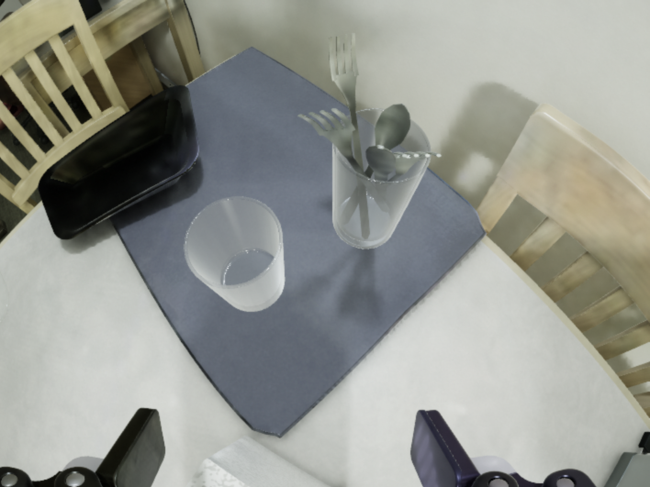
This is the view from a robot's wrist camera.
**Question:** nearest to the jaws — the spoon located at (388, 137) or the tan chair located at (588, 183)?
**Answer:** spoon

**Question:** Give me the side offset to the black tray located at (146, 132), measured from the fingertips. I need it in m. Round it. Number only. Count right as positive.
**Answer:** -0.19

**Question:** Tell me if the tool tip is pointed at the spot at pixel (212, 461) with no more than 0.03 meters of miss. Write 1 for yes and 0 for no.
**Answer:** 0

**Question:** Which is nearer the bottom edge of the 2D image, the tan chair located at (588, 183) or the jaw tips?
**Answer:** the jaw tips

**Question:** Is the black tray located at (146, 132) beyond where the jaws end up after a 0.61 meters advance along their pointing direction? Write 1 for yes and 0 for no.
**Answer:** 0

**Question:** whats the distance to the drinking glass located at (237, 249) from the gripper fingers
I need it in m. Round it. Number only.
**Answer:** 0.24

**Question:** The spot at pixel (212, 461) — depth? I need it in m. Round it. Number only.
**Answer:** 0.18

